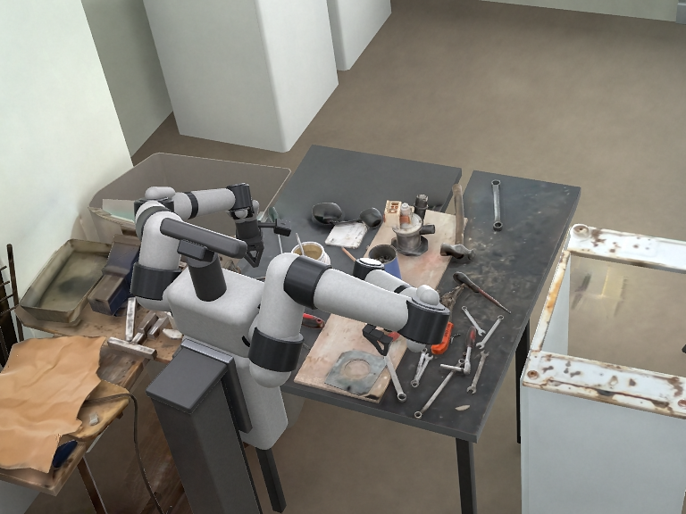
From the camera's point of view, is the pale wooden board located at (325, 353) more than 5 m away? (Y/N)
N.
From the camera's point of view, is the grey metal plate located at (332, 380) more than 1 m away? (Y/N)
Y.
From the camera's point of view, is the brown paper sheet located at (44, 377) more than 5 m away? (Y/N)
N.
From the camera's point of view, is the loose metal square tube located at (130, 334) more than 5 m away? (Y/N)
N.
